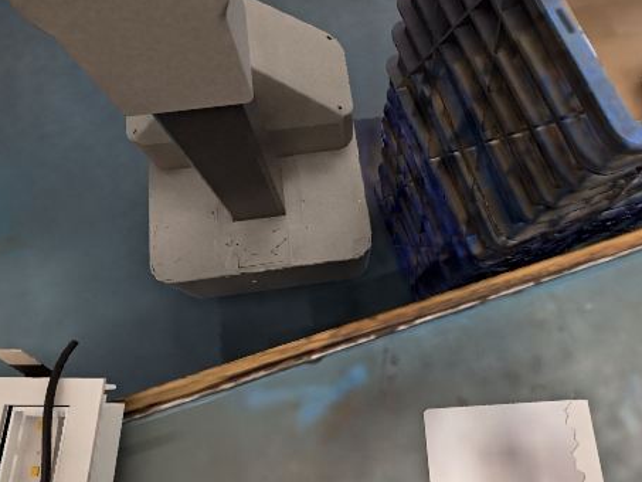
**Question:** Range to the flat rectangular sheet seen at (x=516, y=433)? [centimetres]
**Answer:** Around 18.0 cm.

**Question:** Quick one: the spot at pixel (x=108, y=325) nearer the lens than the spot at pixel (x=148, y=64)? Answer yes or no.
**Answer:** No.

**Question:** How far away does the spot at pixel (x=622, y=119) sit from the point where this was shot? [centimetres]
**Answer:** Around 26.3 cm.

**Question:** Where along the depth axis is the spot at pixel (x=485, y=78), counting from the camera? [centimetres]
**Answer:** Around 41.3 cm.

**Question:** So how far away from us is the spot at pixel (x=132, y=24) in this picture? [centimetres]
**Answer:** Around 38.3 cm.

**Question:** Find the distance between the spot at pixel (x=328, y=43) and the camera. [centimetres]
**Answer:** Around 85.0 cm.

**Question:** How far does the camera sit from the spot at pixel (x=173, y=383)? [centimetres]
**Answer:** Around 20.6 cm.

**Question:** Compute the norm of the vector from the spot at pixel (x=108, y=325) to the spot at pixel (x=173, y=383). [centimetres]
**Answer:** Around 98.7 cm.

